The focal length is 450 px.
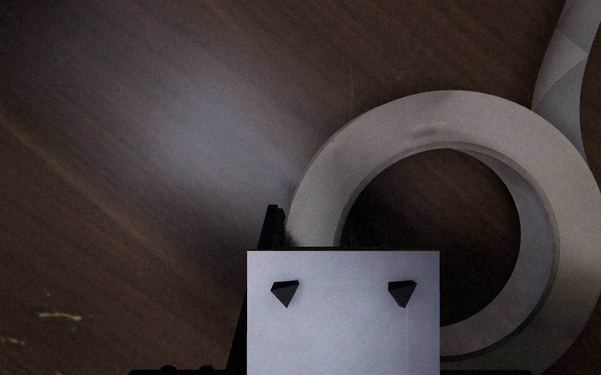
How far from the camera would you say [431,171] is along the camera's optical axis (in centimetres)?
21.4

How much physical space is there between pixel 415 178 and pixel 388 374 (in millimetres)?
160

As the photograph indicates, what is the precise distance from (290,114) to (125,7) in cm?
9.0

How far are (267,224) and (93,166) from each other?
107mm

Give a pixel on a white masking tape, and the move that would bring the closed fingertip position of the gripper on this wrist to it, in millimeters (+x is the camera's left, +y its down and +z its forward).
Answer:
(368, 144), offset (-18, -34, -20)

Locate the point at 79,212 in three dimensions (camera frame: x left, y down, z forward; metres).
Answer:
(0.107, 0.012, 0.218)

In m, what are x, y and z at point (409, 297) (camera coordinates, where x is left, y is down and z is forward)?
(-0.015, 0.015, 0.061)

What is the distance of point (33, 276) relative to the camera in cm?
22.2

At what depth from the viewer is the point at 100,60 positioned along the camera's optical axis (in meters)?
0.209

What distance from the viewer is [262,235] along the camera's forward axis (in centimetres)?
15.1

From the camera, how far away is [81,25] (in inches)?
8.18

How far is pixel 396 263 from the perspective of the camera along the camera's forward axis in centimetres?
6.3

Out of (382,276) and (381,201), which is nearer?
(382,276)

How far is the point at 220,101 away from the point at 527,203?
0.138 meters

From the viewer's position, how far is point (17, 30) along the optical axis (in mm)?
208

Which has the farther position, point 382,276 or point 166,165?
point 166,165

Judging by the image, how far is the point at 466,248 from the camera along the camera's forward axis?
0.219 m
